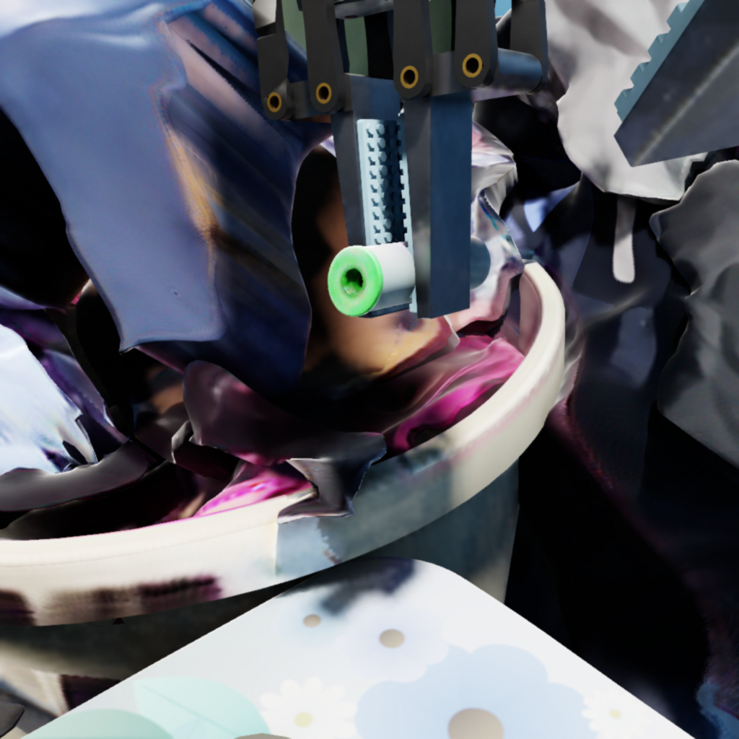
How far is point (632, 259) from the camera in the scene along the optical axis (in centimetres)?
50.2

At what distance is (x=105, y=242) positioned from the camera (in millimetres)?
363

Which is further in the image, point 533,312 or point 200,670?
point 533,312

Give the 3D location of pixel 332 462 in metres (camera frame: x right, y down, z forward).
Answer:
(-0.015, 0.038, 0.352)

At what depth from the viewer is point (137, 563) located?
1.101 ft

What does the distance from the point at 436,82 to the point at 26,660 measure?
30.9cm

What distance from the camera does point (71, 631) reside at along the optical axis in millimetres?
374

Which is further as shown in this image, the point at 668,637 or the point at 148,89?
the point at 668,637

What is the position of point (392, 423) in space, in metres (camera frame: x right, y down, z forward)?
(0.012, 0.028, 0.440)

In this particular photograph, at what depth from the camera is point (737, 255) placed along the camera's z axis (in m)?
0.45

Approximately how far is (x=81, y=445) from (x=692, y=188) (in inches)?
14.37

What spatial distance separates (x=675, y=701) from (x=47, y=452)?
0.46m

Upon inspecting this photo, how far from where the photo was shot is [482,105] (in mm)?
639

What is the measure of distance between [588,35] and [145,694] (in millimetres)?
417

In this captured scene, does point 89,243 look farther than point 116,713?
Yes

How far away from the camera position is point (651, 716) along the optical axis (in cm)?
29.8

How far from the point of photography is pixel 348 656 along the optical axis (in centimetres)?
33.1
